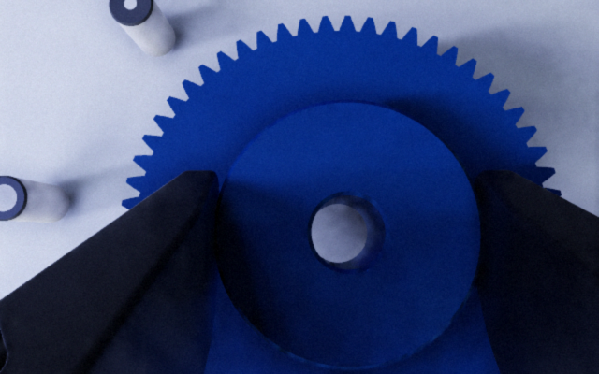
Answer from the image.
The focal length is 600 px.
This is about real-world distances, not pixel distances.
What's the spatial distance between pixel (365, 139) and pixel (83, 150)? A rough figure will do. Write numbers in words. three inches
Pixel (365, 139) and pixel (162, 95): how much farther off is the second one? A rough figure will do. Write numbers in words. two inches
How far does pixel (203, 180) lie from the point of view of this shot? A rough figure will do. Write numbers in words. three inches
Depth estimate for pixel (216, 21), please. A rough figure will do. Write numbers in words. five inches
